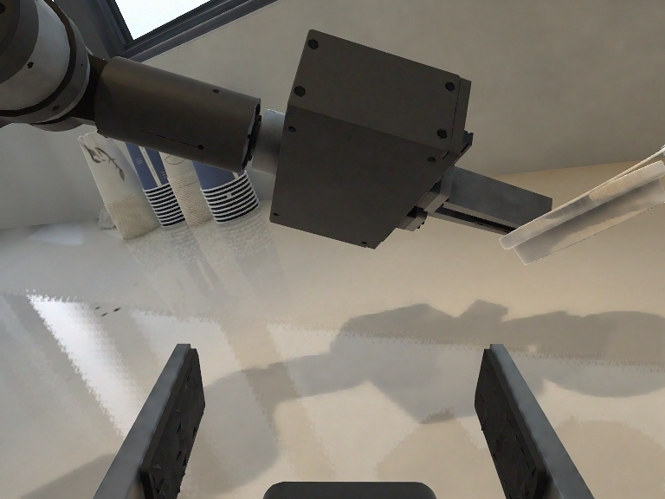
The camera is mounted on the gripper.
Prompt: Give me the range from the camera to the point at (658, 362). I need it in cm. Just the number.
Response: 30.1

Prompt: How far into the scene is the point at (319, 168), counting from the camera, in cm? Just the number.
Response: 26.6

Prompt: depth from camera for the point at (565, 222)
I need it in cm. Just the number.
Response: 23.9

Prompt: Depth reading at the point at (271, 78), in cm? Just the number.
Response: 78.1

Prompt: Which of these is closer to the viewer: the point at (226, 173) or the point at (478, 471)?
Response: point at (478, 471)

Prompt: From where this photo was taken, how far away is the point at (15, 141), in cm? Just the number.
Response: 137.8

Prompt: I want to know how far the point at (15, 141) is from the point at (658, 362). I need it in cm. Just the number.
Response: 158.3

